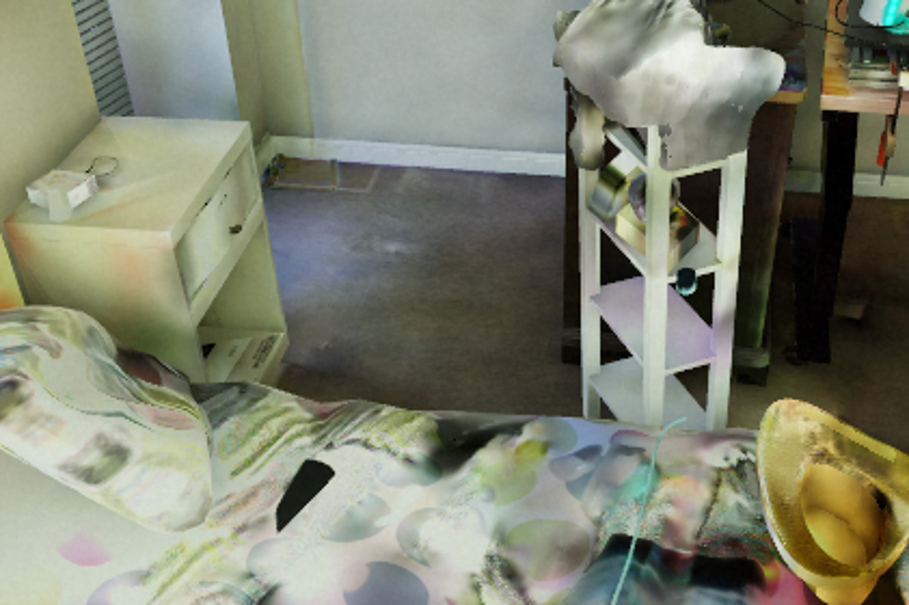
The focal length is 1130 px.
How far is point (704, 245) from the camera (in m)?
2.139
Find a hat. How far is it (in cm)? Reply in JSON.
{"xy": [858, 504], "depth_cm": 178.4}
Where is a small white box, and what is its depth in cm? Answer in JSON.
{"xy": [78, 193], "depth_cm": 223.1}
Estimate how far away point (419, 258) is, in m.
3.227
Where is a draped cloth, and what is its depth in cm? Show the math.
Pixel: (683, 76)
Edge pixels: (570, 88), (764, 48)
Size in pixels = √((764 − 570)² + (88 − 48)²) = 198 px
Actual size ≈ 33.5 cm
Depth = focal length × actual size / size in pixels = 1130 × 33.5 / 198 = 191.2 cm
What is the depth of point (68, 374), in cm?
181.1
